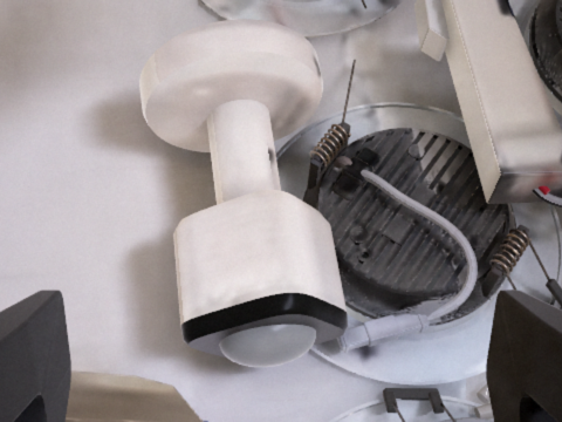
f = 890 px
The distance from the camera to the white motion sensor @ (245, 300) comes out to 27.3 cm.
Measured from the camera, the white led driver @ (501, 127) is 30.3 cm away.
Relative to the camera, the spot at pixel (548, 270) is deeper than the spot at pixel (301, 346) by 5.1 cm.
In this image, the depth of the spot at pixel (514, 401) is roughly 11.0 cm.
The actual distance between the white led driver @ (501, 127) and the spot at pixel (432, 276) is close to 5.6 cm.
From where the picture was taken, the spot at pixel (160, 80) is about 30.7 cm away.
